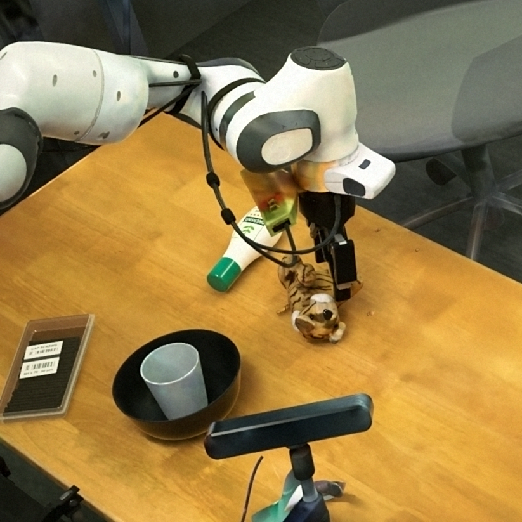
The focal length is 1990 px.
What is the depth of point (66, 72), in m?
2.261
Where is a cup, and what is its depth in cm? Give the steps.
Location: (185, 384)
Edges: (149, 389), (201, 371)
Size in the image = sqrt((201 - 149)^2 + (389 - 371)^2) = 55 px
Actual size: about 7.0 cm
Distance from the camera = focal length * actual size / size in the image = 1990 * 7.0 / 55 = 253.3 cm
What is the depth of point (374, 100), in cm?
339.6
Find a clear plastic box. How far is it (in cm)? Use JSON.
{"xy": [48, 377], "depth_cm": 268.2}
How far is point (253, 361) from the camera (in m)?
2.639
